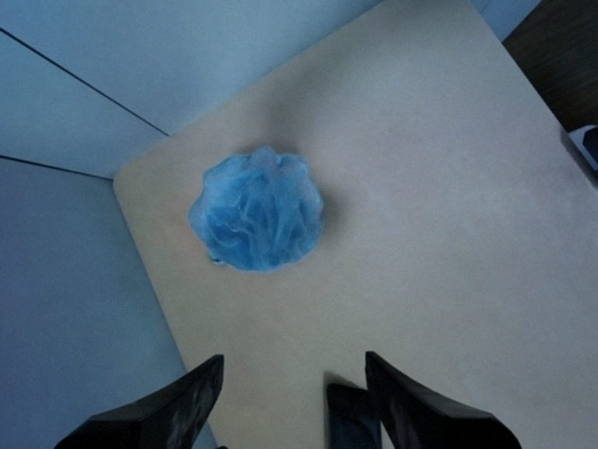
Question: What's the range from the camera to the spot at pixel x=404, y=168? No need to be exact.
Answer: Approximately 24 cm.

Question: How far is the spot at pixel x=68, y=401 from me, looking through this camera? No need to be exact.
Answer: Approximately 16 cm.

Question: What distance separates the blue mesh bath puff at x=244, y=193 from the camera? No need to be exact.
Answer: Approximately 16 cm.

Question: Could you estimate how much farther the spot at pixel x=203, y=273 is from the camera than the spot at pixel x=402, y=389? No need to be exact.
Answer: Approximately 18 cm.

